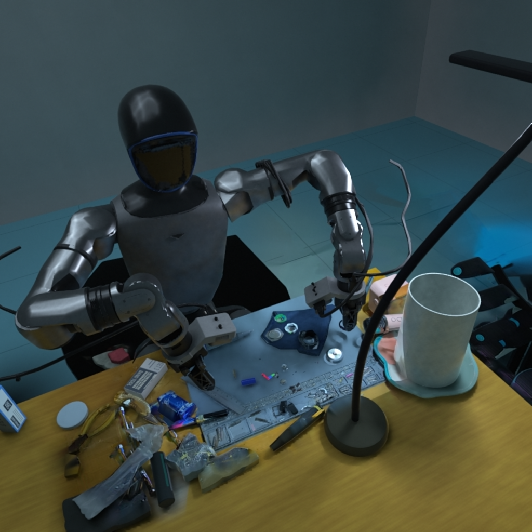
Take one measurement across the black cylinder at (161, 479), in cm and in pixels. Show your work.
Real span ≈ 8.6 cm
Endpoints: (156, 451), (167, 506)
Span in pixels = √((167 − 156)² + (506 − 451)²) = 56 px
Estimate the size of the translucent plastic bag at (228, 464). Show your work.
Real span ≈ 9.9 cm
Endpoints: (199, 480), (254, 451)
Span in pixels = √((254 − 199)² + (480 − 451)²) = 62 px
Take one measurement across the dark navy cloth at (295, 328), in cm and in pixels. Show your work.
Real span ≈ 13.6 cm
Endpoints: (268, 322), (327, 336)
Span in pixels = √((327 − 268)² + (336 − 322)²) = 61 px
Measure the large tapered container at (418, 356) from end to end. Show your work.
Real span ≈ 21.1 cm
Endpoints: (417, 383), (450, 275)
Span in pixels = √((450 − 417)² + (383 − 275)²) = 113 px
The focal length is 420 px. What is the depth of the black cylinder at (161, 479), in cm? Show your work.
Distance from the camera = focal length × real span ÷ span in pixels = 420 × 8.6 ÷ 56 = 64.5 cm
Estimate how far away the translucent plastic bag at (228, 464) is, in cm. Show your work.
Distance from the camera = focal length × real span ÷ span in pixels = 420 × 9.9 ÷ 62 = 67.1 cm
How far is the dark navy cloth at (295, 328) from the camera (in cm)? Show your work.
Distance from the camera = focal length × real span ÷ span in pixels = 420 × 13.6 ÷ 61 = 93.6 cm
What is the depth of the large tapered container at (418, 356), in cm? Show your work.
Distance from the camera = focal length × real span ÷ span in pixels = 420 × 21.1 ÷ 113 = 78.4 cm
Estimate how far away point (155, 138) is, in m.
0.589
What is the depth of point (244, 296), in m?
1.477
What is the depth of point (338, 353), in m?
0.852
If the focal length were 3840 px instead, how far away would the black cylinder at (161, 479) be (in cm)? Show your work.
Distance from the camera = focal length × real span ÷ span in pixels = 3840 × 8.6 ÷ 56 = 589.7 cm
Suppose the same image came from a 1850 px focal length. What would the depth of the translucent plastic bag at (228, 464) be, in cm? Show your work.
Distance from the camera = focal length × real span ÷ span in pixels = 1850 × 9.9 ÷ 62 = 295.4 cm
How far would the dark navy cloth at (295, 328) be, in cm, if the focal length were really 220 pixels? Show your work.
Distance from the camera = focal length × real span ÷ span in pixels = 220 × 13.6 ÷ 61 = 49.0 cm
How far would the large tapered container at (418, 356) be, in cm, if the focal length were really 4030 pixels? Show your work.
Distance from the camera = focal length × real span ÷ span in pixels = 4030 × 21.1 ÷ 113 = 752.5 cm
